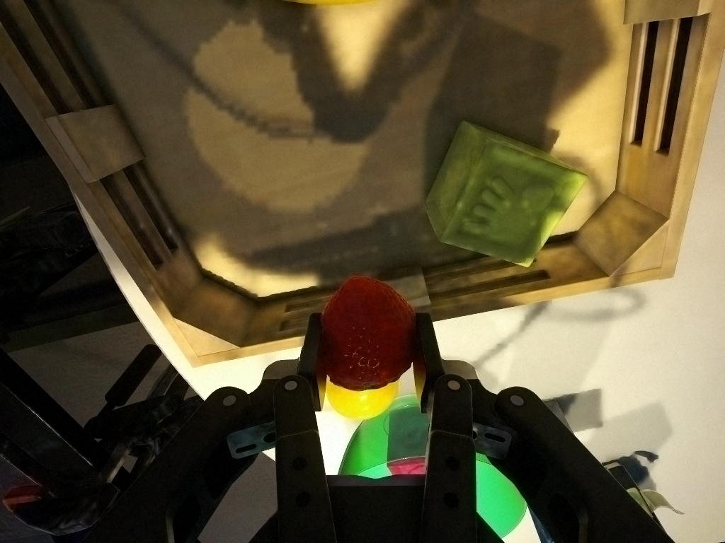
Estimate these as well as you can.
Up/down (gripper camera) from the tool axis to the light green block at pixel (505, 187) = up
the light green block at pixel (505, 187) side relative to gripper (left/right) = right
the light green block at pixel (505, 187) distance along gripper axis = 0.042 m
